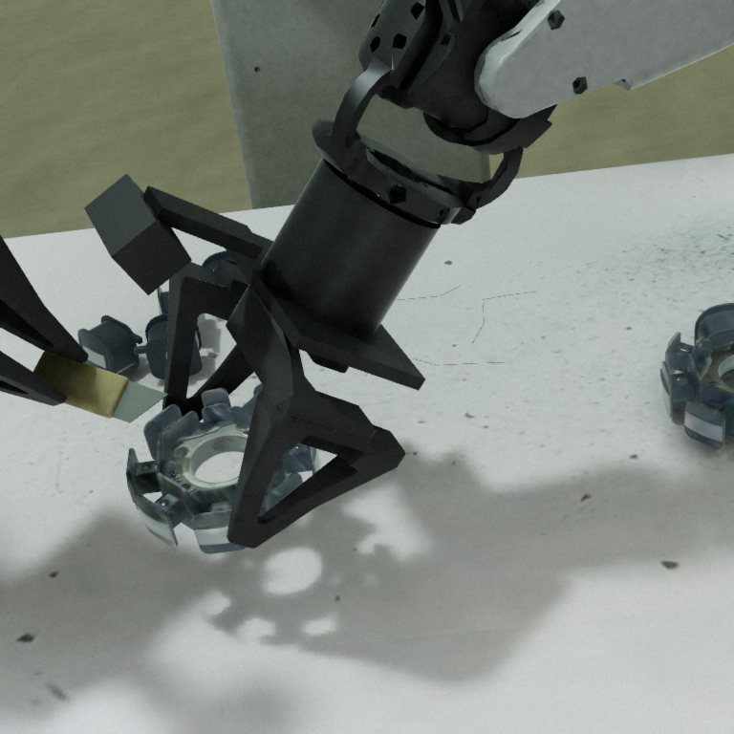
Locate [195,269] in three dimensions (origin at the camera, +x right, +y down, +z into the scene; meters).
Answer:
(-0.078, -0.044, 0.666)

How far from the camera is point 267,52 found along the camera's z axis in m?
1.040

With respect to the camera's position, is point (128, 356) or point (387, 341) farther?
point (128, 356)

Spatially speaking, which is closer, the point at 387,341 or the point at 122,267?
the point at 122,267

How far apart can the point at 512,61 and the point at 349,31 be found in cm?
50.2

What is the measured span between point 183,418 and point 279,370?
0.101 meters

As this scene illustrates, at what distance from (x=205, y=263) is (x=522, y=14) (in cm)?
32.2

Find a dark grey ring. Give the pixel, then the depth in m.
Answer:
(172,432), 0.664 m

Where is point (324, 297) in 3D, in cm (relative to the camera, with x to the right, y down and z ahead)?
(-1.7, -2.8, 59.8)

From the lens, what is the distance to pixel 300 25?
40.50 inches

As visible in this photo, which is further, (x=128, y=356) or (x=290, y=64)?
(x=290, y=64)

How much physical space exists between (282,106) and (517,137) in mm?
502

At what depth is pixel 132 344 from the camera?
0.809m

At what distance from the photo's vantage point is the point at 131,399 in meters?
0.641

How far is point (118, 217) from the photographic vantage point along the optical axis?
568 millimetres

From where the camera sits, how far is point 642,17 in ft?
1.866

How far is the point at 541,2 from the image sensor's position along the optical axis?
55.4cm

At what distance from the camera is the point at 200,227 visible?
576 millimetres
